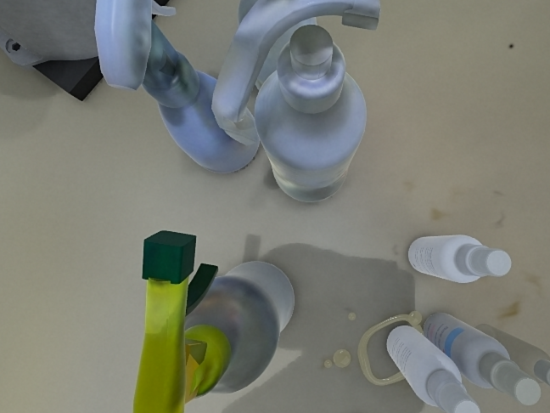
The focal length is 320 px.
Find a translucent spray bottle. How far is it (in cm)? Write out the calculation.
Location: (289, 145)
Edge pixels: (258, 135), (362, 138)
Apparent size = sqrt((362 - 258)**2 + (138 - 135)**2) = 104 px
Actual size ~ 6.4 cm
Depth = focal length * actual size / apparent size = 320 * 6.4 / 104 = 19.7 cm
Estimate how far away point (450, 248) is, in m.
0.240
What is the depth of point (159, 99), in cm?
20.7
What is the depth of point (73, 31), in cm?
29.7
